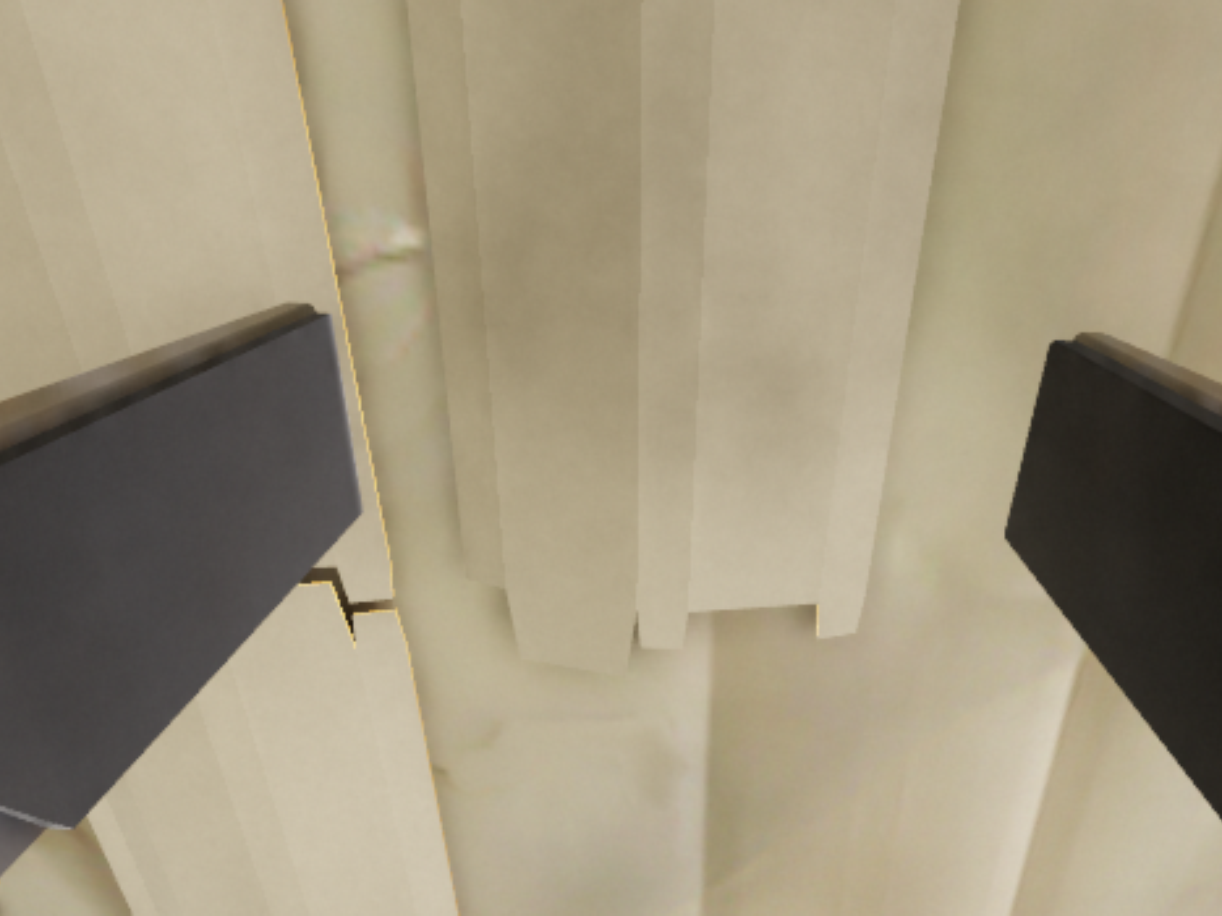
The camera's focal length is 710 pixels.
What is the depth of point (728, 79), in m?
0.103
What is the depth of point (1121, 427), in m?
0.073
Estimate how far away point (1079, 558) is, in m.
0.079
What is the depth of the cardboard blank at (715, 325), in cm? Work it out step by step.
Real size ≈ 8.2 cm
Edge pixels: (439, 325), (907, 325)
Size in pixels = 907 - 439 = 468 px
Depth = focal length * real size / size in pixels = 710 * 8.2 / 468 = 12.4 cm
